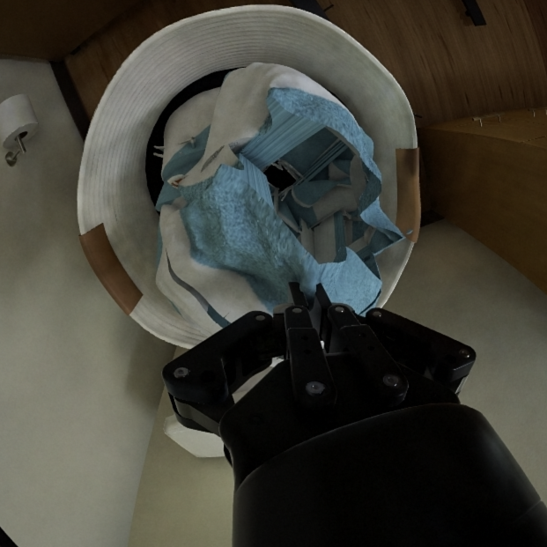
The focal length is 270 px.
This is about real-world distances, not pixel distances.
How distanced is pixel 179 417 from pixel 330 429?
0.190 ft

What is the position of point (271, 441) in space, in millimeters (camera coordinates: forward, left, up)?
(63, 0, -45)

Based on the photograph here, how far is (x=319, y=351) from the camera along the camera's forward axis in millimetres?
92

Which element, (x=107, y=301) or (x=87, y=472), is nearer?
(x=87, y=472)

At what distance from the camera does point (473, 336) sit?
523 millimetres

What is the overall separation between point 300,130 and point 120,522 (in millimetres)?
836

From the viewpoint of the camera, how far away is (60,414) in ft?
1.354

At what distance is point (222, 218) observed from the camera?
16.2 cm

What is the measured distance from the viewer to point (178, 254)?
19.9 cm

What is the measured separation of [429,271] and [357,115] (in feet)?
2.097

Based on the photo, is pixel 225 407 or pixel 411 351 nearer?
pixel 225 407

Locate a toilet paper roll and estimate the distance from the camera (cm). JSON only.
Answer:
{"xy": [10, 121], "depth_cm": 35.5}

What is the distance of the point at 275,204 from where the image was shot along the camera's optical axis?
1.223 ft

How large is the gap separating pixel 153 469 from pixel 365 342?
0.768 m

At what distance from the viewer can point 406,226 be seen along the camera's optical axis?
1.000 ft

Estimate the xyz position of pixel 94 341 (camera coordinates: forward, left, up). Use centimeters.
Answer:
(61.4, 49.3, -18.6)

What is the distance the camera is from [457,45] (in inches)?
26.27

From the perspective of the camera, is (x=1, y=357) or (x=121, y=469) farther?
(x=121, y=469)
